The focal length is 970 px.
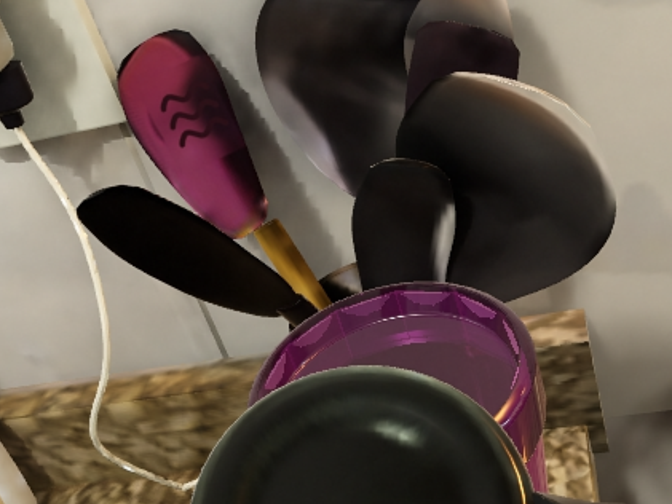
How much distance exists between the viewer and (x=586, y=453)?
51.8 centimetres

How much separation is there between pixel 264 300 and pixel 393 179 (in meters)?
0.08

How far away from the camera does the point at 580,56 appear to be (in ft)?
1.44

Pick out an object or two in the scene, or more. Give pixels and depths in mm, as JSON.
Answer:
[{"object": "small black spoon", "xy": [391, 204], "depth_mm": 342}, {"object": "magenta spatula", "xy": [192, 115], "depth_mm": 448}, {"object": "black utensil", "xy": [139, 212], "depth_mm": 329}]

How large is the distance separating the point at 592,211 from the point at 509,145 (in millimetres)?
34

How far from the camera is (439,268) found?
14.47 inches

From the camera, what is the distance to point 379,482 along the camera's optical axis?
0.733ft

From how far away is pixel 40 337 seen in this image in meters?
0.58

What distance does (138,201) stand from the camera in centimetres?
32.3

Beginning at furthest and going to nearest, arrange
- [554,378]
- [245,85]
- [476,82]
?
[554,378]
[245,85]
[476,82]

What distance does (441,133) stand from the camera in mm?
323

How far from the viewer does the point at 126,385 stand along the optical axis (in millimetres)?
578

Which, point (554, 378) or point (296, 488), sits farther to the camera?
point (554, 378)

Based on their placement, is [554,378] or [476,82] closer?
[476,82]

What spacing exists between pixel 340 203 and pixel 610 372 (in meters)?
0.18

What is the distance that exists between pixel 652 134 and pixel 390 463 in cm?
28.8

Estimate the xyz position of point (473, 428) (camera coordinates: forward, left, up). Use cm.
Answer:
(22.8, -3.2, -4.1)

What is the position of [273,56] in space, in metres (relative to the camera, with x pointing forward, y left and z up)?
(0.432, 0.028, 0.087)
